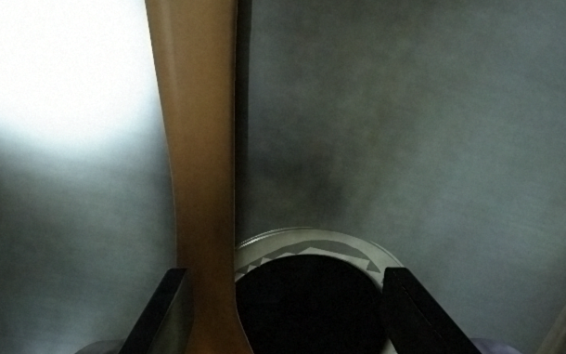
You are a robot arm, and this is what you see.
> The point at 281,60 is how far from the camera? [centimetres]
9.6 centimetres
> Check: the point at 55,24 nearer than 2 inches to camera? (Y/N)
N
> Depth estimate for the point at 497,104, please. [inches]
4.3 inches
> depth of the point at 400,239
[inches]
4.8 inches
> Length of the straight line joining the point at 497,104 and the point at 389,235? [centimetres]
6.5 centimetres
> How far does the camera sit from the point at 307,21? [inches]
3.7 inches
